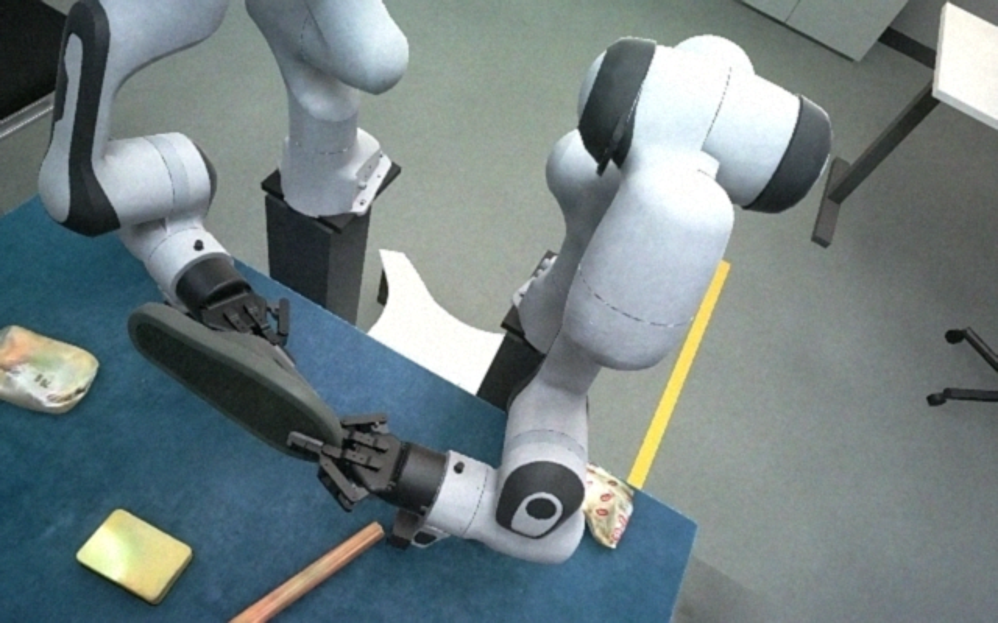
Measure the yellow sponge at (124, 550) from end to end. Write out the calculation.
Real size ≈ 11.3 cm
Edge pixels: (95, 534), (177, 580)
Apparent size = √((177 − 95)² + (580 − 534)²) = 94 px
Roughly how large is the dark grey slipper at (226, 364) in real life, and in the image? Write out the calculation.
Real size ≈ 26.5 cm
Edge pixels: (143, 305), (341, 446)
Apparent size = √((341 − 143)² + (446 − 305)²) = 243 px
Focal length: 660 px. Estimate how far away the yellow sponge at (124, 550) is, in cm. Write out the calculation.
Depth = focal length × real size / apparent size = 660 × 11.3 / 94 = 79.3 cm
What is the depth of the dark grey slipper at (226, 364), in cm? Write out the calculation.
Depth = focal length × real size / apparent size = 660 × 26.5 / 243 = 72.0 cm
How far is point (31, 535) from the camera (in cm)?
80.3
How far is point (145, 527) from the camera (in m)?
0.810
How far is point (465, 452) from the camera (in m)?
1.002
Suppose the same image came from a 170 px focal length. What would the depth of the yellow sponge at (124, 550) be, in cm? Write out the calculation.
Depth = focal length × real size / apparent size = 170 × 11.3 / 94 = 20.4 cm
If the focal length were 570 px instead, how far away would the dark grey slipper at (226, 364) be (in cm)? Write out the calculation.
Depth = focal length × real size / apparent size = 570 × 26.5 / 243 = 62.2 cm
